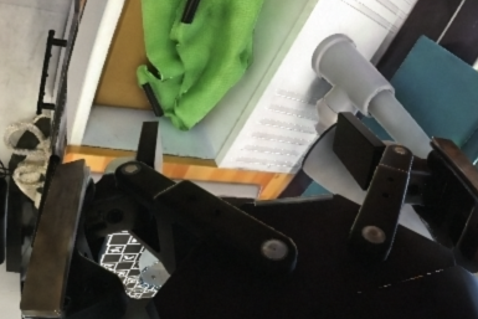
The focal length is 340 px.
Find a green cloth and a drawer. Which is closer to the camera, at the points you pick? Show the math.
Green cloth: pixel (207, 39), depth: about 34.1 cm
Drawer: pixel (75, 11), depth: about 58.2 cm
Compare the depths: 34.1 < 58.2
Closer to the camera: green cloth
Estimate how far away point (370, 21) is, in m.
0.294
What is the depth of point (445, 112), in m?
0.228
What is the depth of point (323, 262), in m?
0.075
